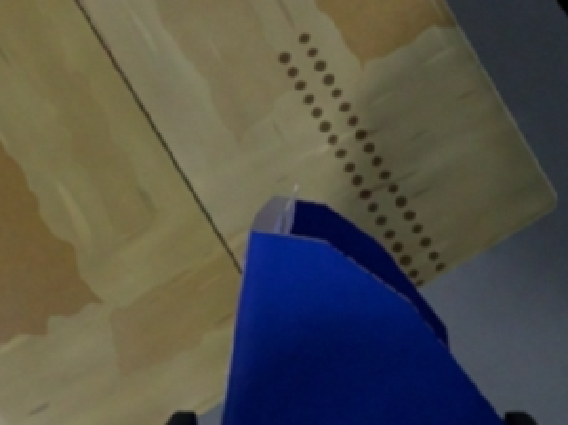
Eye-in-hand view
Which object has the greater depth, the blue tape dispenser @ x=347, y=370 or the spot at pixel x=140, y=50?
the spot at pixel x=140, y=50
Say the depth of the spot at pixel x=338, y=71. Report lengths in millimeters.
206 mm
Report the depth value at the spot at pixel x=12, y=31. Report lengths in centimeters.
20.8 cm
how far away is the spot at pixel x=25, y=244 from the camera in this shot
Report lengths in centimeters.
21.2 cm
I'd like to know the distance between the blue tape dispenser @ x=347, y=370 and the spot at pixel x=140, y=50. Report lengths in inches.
4.6 in
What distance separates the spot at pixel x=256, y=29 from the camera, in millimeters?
205 mm
